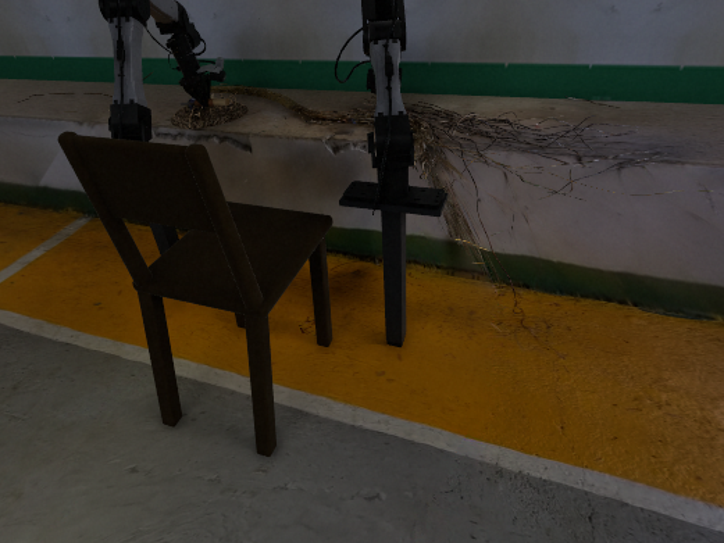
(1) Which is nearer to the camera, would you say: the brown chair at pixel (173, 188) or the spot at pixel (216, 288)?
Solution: brown chair at pixel (173, 188)
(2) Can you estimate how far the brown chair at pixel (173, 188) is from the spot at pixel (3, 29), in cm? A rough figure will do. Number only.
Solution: 200
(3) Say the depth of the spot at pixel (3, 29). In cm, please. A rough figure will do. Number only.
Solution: 196
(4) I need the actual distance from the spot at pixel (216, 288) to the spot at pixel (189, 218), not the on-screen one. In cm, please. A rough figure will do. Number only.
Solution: 18
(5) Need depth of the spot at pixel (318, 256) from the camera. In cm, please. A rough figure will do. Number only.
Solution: 106
